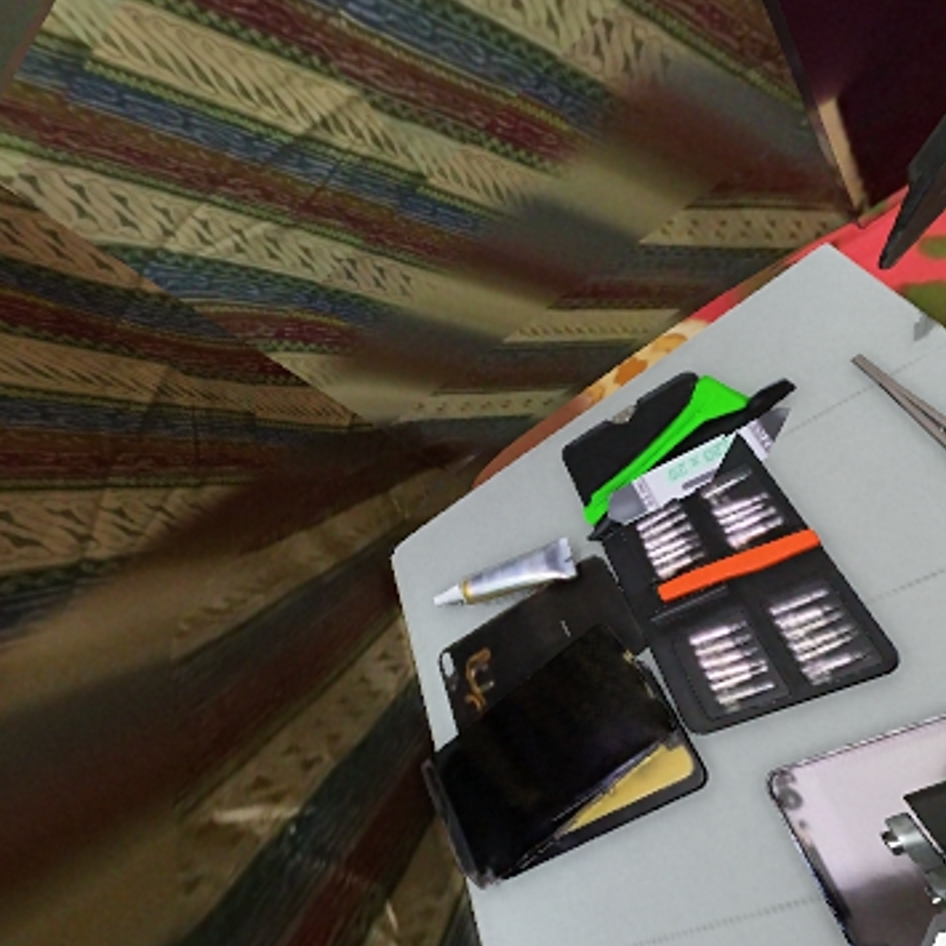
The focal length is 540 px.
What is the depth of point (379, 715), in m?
0.364
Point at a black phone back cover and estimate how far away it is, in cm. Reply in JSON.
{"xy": [558, 616], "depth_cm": 35.3}
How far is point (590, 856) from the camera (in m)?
0.293
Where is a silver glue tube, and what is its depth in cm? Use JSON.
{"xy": [502, 574], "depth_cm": 37.5}
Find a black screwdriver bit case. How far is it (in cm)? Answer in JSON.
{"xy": [803, 603], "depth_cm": 26.8}
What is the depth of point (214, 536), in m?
0.339
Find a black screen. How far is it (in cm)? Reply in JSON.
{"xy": [590, 723], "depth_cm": 30.9}
